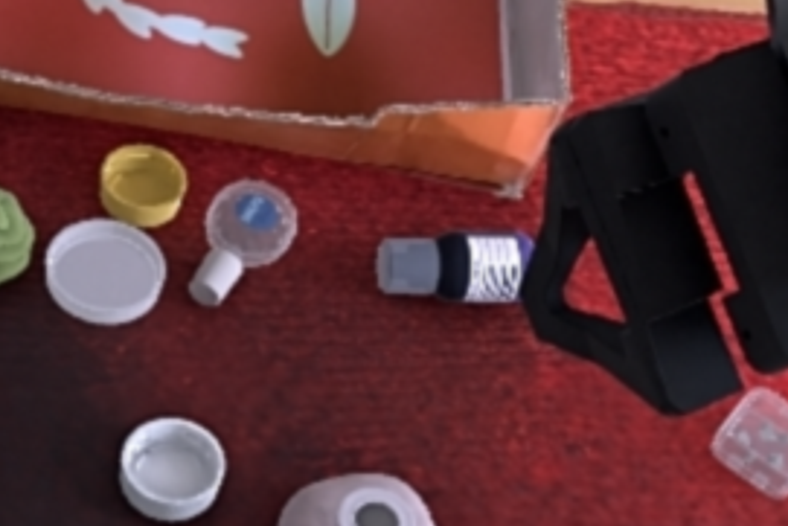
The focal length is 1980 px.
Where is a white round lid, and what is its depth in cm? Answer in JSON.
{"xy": [126, 280], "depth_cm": 73.9}
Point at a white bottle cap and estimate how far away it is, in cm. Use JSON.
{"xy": [175, 489], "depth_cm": 69.2}
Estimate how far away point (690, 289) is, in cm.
41.9
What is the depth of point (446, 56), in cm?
85.3
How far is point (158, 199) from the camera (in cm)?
76.3
